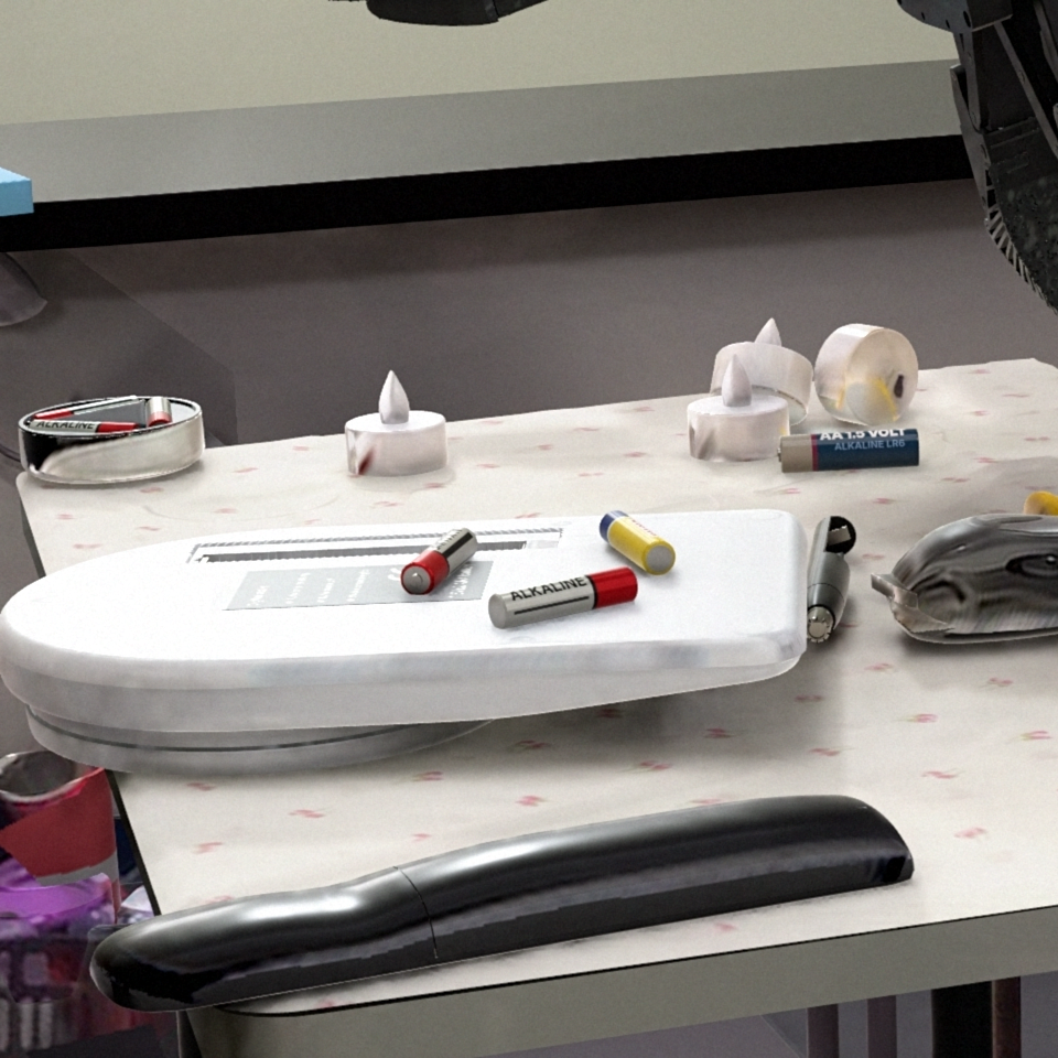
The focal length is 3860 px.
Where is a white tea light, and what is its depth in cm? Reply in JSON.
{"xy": [378, 451], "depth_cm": 139.7}
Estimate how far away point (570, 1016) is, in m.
0.899
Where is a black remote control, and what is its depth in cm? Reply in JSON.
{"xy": [375, 914], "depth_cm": 89.8}
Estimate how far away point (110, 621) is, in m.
1.084
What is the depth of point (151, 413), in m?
1.426
